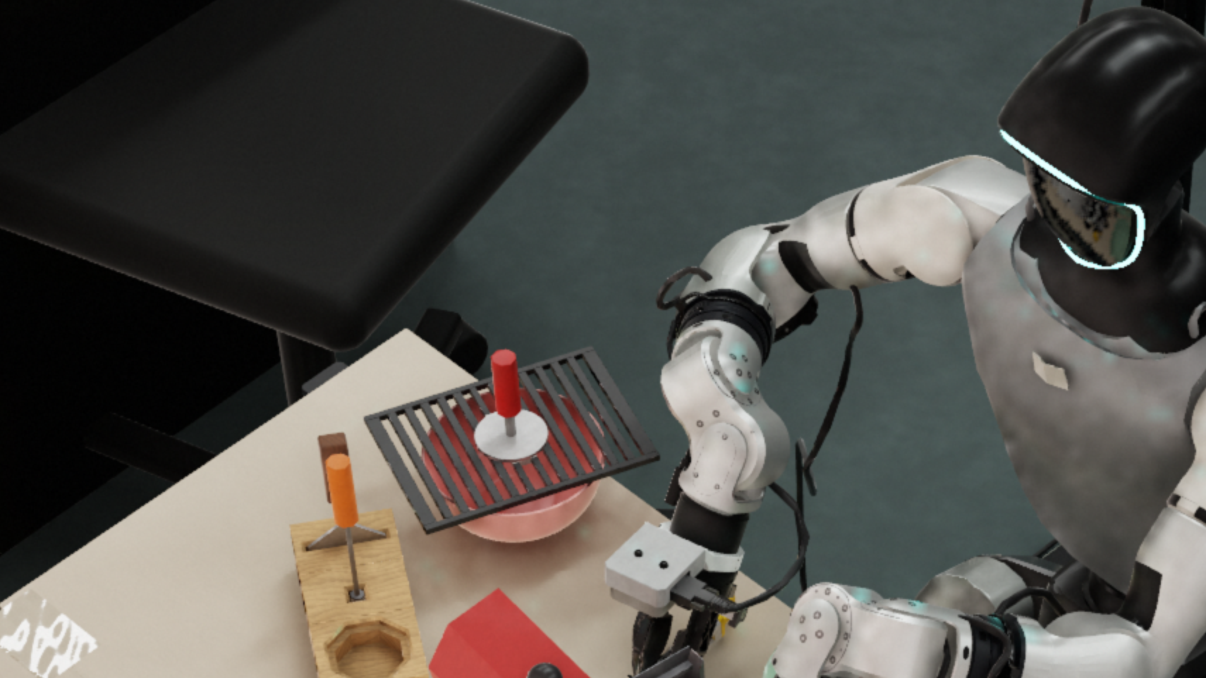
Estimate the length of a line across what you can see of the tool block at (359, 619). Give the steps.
True size ≈ 7.3 cm
Opposite edges: (309, 630), (414, 609)
Size in pixels = √((414 − 309)² + (630 − 609)²) = 107 px
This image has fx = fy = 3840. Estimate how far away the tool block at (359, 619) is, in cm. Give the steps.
Depth = focal length × true size ÷ size in pixels = 3840 × 7.3 ÷ 107 = 262.0 cm
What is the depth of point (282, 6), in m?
3.597
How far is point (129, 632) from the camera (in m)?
2.669
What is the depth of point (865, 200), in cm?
257.6
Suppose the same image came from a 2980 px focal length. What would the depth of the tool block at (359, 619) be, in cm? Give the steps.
Depth = focal length × true size ÷ size in pixels = 2980 × 7.3 ÷ 107 = 203.3 cm
